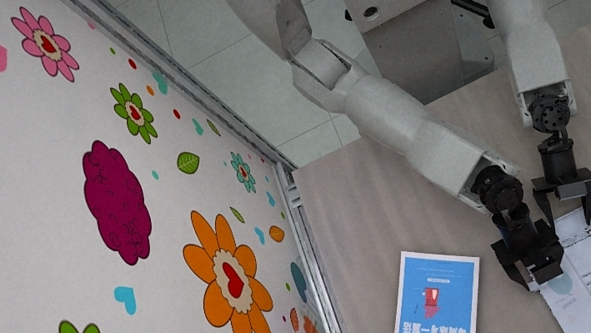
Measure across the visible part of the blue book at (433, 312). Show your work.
Real size ≈ 15.5 cm
Edges: (396, 309), (476, 317)
Apparent size = √((476 − 396)² + (317 − 309)²) = 80 px
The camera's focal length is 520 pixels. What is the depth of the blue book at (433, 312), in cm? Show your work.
Distance = focal length × real size / apparent size = 520 × 15.5 / 80 = 100.8 cm
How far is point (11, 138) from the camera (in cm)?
50.7
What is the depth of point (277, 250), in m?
1.071
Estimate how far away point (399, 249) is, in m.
1.084
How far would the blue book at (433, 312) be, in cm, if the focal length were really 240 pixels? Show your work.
Distance = focal length × real size / apparent size = 240 × 15.5 / 80 = 46.5 cm
